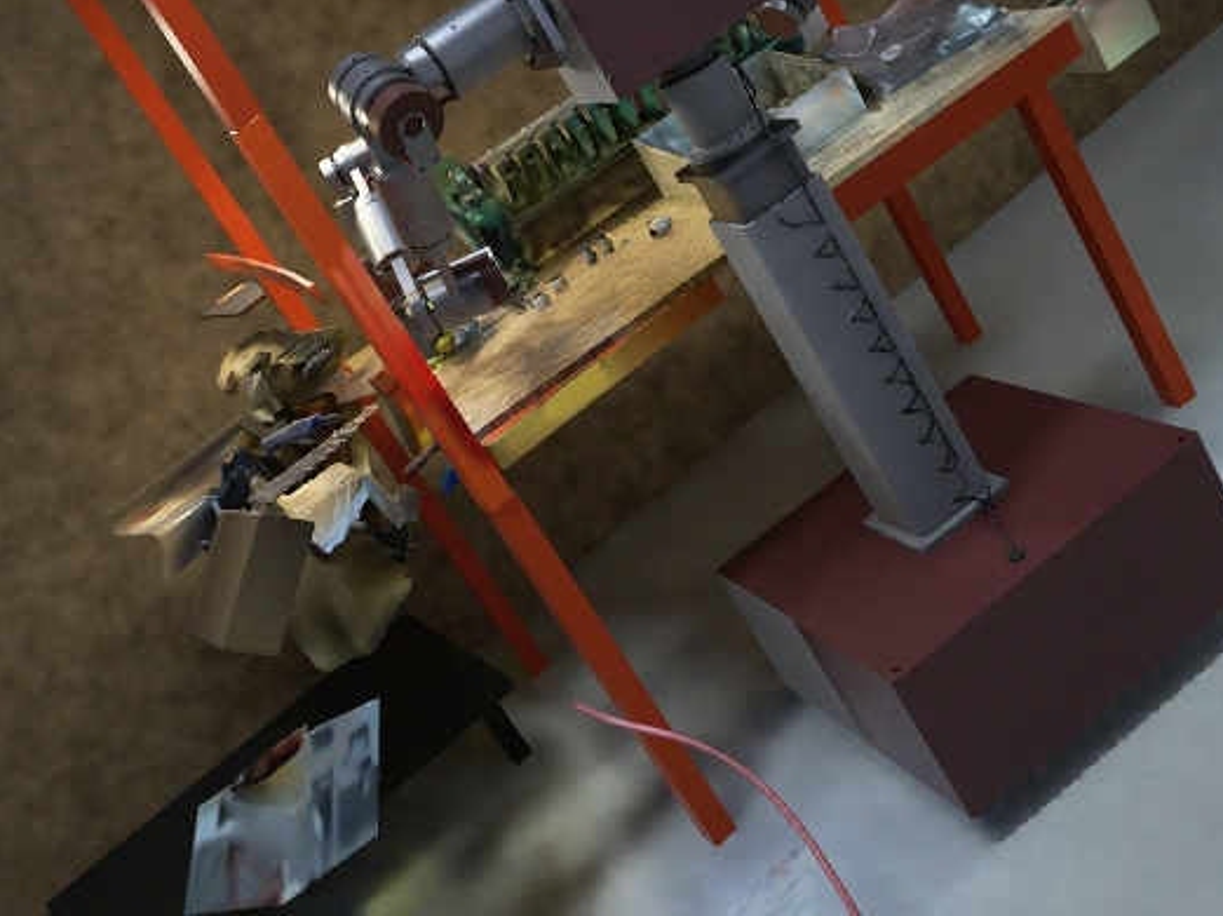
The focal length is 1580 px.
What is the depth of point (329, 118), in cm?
340.8
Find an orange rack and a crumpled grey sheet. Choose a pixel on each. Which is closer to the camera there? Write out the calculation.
Orange rack: pixel (301, 217), depth ~ 217.7 cm
Crumpled grey sheet: pixel (874, 48), depth ~ 296.4 cm
Comparison: 217.7 < 296.4
Closer: orange rack
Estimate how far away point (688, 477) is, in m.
3.805
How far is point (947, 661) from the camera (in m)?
2.135
